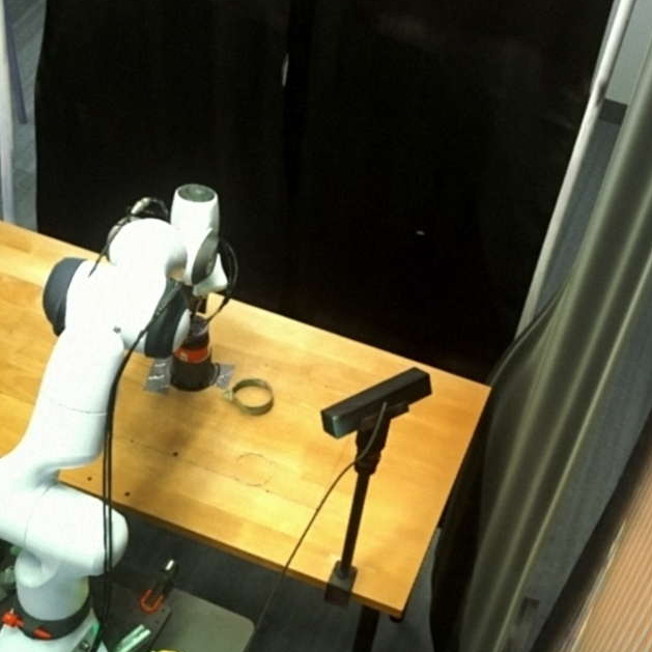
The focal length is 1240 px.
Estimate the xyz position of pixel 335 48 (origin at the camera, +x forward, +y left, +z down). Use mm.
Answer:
(2559, -19, -565)

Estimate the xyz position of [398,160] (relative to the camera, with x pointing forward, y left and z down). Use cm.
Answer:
(265.0, -15.4, -35.0)

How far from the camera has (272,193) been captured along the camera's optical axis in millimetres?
2764

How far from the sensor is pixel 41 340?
101.19 inches

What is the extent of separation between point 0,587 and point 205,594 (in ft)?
3.607

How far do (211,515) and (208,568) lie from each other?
97.2 cm

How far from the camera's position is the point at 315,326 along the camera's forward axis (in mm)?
3098

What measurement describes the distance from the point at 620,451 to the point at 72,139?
182.9cm

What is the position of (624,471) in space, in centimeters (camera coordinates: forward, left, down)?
(198.6, -48.0, 23.3)

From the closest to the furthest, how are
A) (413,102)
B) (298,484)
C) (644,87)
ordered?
(644,87)
(298,484)
(413,102)

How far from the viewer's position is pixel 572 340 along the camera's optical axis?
74.09 inches

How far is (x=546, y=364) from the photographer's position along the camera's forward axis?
2.113 meters

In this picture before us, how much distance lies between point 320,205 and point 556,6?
0.778 m

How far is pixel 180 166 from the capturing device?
9.390ft

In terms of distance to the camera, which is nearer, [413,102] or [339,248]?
[413,102]

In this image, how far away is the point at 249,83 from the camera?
2.590 metres

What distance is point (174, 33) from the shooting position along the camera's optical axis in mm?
2601

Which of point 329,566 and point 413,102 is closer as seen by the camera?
point 329,566

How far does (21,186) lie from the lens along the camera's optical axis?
13.880 ft

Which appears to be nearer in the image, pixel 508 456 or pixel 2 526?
pixel 2 526

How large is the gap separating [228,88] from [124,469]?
83.6 cm

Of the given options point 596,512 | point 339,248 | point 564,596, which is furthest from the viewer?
point 596,512

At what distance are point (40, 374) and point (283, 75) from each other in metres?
0.777
